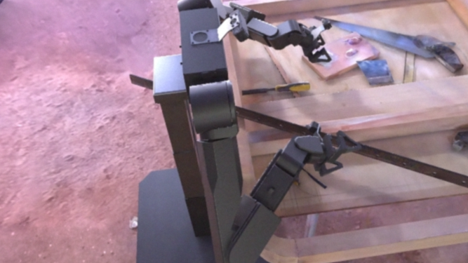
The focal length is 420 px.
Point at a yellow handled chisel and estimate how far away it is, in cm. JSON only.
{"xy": [290, 86], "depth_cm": 156.4}
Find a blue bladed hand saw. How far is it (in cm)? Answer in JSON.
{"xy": [418, 47], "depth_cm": 169.4}
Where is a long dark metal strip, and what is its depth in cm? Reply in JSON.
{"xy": [456, 177], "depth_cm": 119.0}
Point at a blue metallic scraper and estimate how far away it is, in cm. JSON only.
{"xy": [375, 77], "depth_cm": 160.1}
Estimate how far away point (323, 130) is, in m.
1.37
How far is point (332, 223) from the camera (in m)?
2.13
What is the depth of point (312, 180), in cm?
133.5
